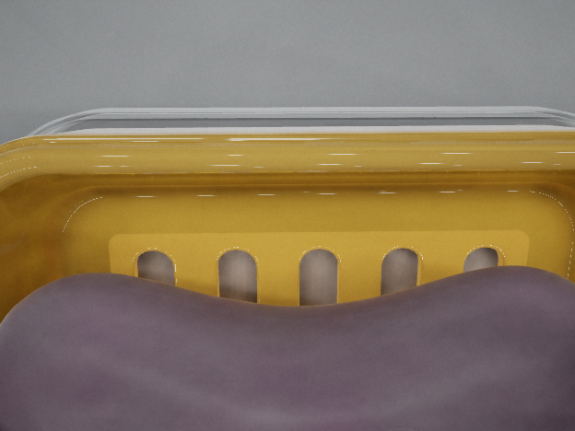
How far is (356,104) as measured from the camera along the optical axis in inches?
5.63

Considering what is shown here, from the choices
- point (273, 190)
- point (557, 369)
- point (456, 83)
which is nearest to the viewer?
point (557, 369)

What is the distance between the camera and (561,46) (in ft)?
0.457

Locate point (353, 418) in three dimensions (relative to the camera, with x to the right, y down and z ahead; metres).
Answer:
(0.008, 0.026, 0.078)

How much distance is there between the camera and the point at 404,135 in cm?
9.7

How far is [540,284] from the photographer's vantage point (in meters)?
0.085

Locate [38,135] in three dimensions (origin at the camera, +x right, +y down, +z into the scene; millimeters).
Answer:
(-39, -13, 97)

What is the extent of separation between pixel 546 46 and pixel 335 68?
48 millimetres

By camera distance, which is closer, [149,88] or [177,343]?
[177,343]

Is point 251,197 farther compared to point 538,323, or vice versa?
point 251,197

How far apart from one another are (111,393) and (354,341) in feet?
0.107

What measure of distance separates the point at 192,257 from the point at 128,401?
4.8 centimetres

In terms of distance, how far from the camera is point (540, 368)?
8.0cm

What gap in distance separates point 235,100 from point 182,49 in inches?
0.65

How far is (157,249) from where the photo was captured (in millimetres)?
124

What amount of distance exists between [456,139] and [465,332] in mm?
32

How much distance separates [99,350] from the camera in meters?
0.080

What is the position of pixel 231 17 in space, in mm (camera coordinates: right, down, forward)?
(-12, -44, 137)

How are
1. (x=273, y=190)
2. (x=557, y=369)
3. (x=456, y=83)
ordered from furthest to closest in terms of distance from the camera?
(x=456, y=83) → (x=273, y=190) → (x=557, y=369)

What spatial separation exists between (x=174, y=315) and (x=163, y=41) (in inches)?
3.04

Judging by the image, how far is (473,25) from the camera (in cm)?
13.8

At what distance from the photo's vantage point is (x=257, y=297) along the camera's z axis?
128 mm

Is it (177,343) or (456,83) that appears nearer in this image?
(177,343)
